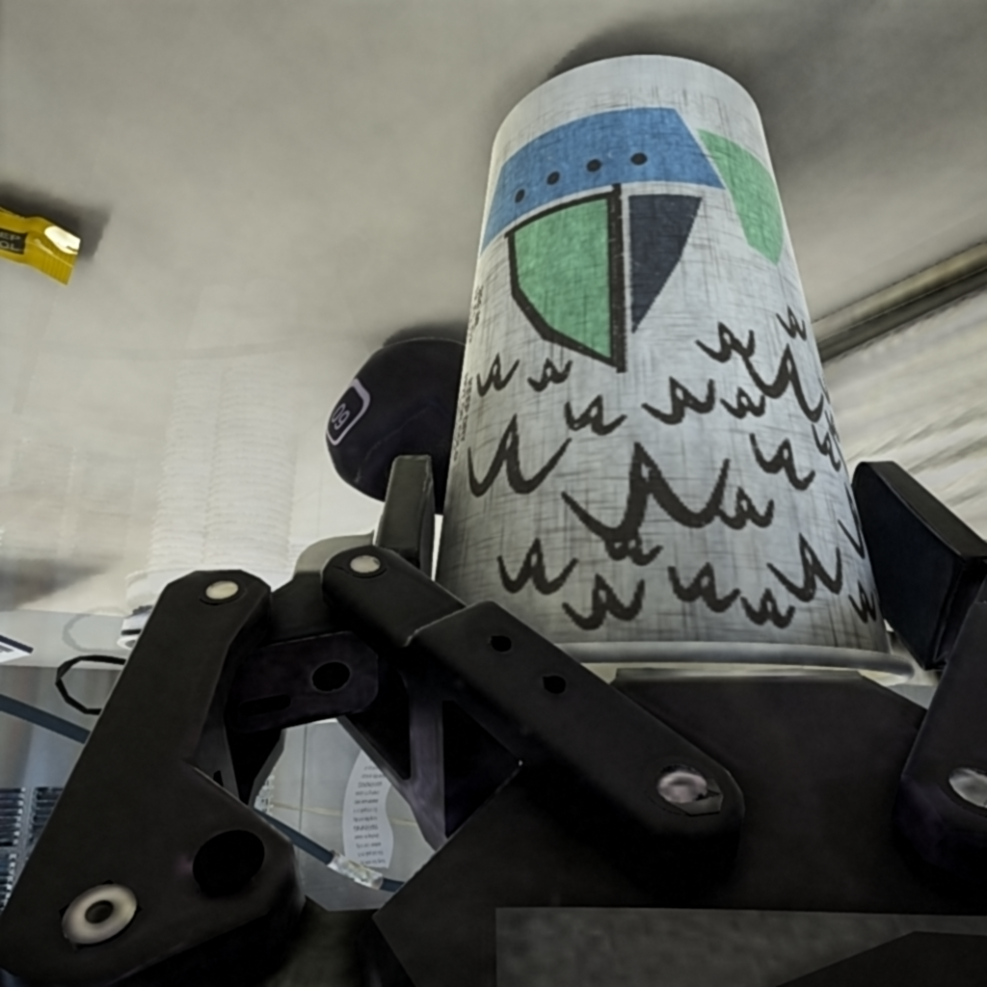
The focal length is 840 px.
> how far is the yellow condiment packet located at x=58, y=247 off the gripper line vertically in the hand cam
Answer in meters.
0.032 up
> left/right distance from the fingertips to the yellow condiment packet located at x=58, y=247
Answer in meters.
0.143 to the left
> How much approach distance remains between the fingertips and the yellow condiment packet located at x=58, y=247, in meters? Digits only.
0.075
